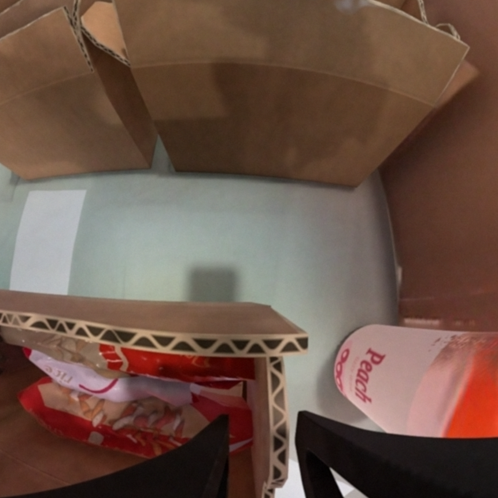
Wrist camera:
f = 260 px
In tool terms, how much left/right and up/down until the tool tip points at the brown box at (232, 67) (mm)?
11 to the left, 167 up

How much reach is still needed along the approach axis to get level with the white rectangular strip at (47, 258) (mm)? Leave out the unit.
165

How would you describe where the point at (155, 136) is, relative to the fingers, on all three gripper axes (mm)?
100 to the left, 198 up, 179 forward

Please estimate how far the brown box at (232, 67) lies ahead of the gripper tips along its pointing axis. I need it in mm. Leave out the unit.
42

